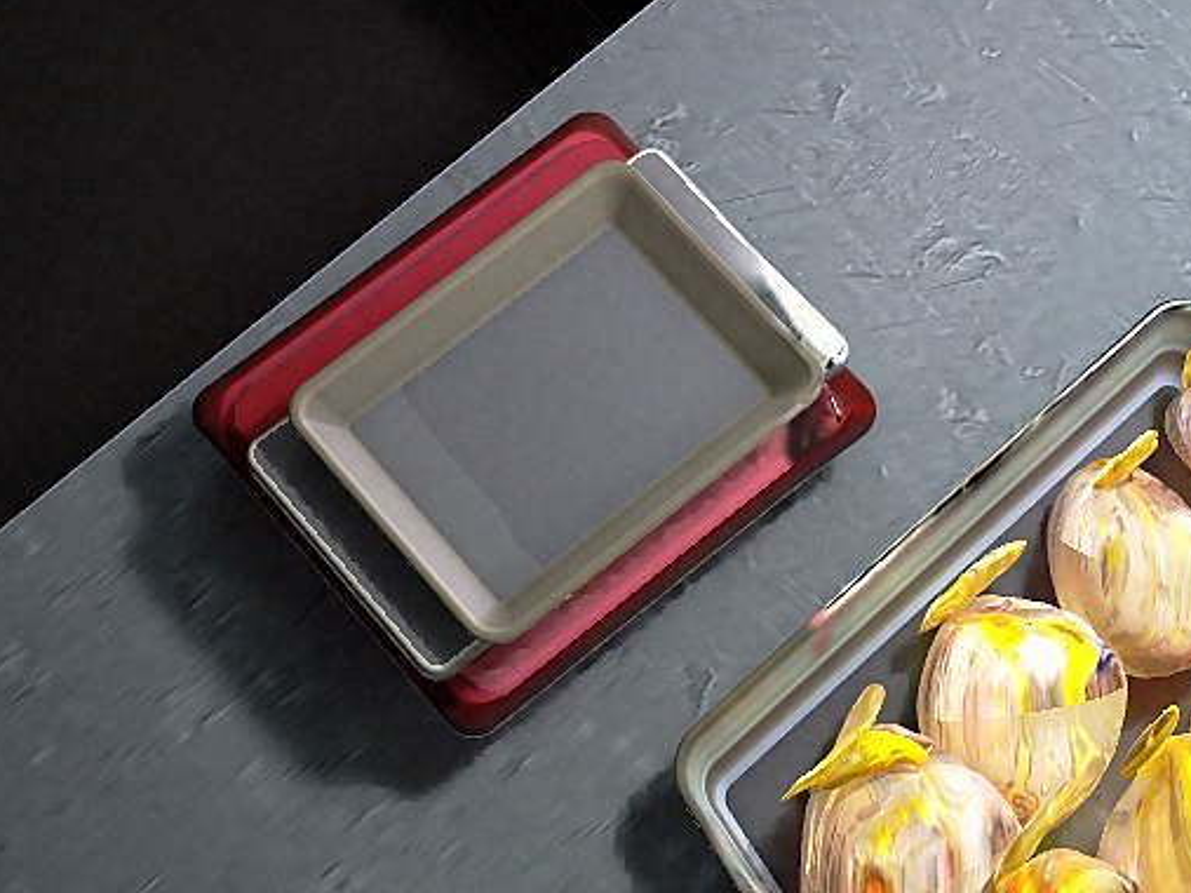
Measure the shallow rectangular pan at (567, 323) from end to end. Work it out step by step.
Real span ≈ 27.2 cm
Endpoints: (381, 533), (723, 261)
Span in pixels = sqrt((723 - 381)^2 + (533 - 261)^2) = 437 px
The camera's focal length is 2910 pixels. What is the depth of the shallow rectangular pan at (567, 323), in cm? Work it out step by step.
Distance from the camera = focal length * real span / span in pixels = 2910 * 27.2 / 437 = 181.1 cm
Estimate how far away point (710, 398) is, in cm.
181.8
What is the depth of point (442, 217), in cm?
190.2
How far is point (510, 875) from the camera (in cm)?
181.6
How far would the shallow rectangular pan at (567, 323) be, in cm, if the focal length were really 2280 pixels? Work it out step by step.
Distance from the camera = focal length * real span / span in pixels = 2280 * 27.2 / 437 = 141.9 cm
